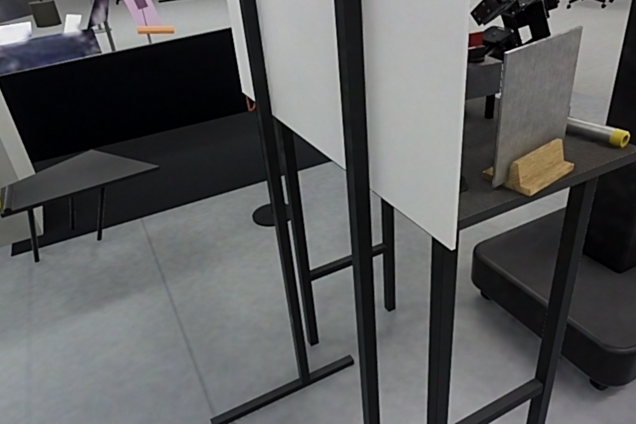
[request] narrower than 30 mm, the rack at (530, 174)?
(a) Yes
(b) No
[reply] (b) No
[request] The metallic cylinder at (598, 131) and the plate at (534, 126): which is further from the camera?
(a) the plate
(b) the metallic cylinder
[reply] (b) the metallic cylinder
